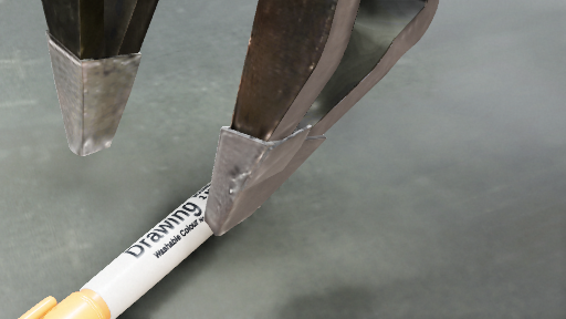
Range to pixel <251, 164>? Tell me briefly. Pixel <251, 164> is at a depth of 0.262 m.
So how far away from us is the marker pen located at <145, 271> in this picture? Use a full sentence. The range from the camera to the marker pen located at <145, 271> is 0.294 m.
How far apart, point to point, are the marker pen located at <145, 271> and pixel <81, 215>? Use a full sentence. In the real scene, the marker pen located at <145, 271> and pixel <81, 215> are separated by 0.042 m, point to point.
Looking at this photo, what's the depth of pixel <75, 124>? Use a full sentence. From where the picture was taken, pixel <75, 124> is about 0.293 m away.
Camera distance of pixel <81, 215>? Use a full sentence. Relative to the camera, pixel <81, 215> sits at a depth of 0.326 m.
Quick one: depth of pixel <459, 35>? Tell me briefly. Looking through the camera, pixel <459, 35> is about 0.416 m away.
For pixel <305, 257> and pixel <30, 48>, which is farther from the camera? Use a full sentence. Measured from the camera, the farther of pixel <305, 257> and pixel <30, 48> is pixel <30, 48>.
